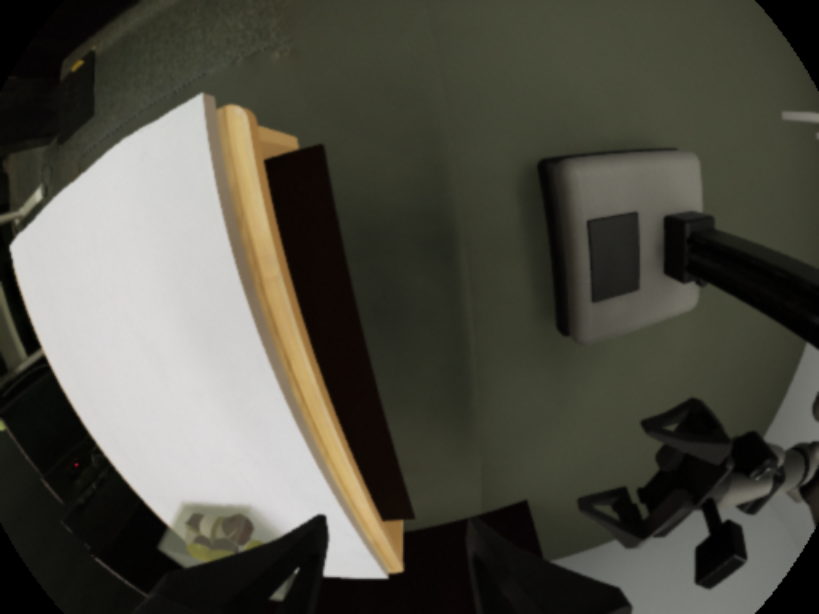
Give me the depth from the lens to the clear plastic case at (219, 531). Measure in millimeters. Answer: I'd estimate 327 millimeters.
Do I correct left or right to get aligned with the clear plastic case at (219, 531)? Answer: Should be left.
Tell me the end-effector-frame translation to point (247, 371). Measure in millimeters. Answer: The hand-frame displacement from the fingertips to point (247, 371) is 151 millimeters left, 19 millimeters up and 170 millimeters forward.
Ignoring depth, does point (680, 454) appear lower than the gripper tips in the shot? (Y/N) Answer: N.
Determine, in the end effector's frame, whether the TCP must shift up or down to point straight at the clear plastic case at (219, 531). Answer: For pointing at the clear plastic case at (219, 531), the required vertical shift in the end effector's frame is down.
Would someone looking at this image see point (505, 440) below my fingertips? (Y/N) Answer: N.
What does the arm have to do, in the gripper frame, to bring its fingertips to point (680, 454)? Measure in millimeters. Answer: The fingertips will meet point (680, 454) after a gripper-frame move of 247 millimeters right, 46 millimeters down and 81 millimeters forward.
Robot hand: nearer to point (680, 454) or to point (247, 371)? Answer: My pick is point (247, 371).
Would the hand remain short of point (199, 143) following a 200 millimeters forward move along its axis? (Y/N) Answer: N.
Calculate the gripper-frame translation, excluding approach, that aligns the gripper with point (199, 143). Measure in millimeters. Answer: 165 millimeters left and 217 millimeters up should do it.
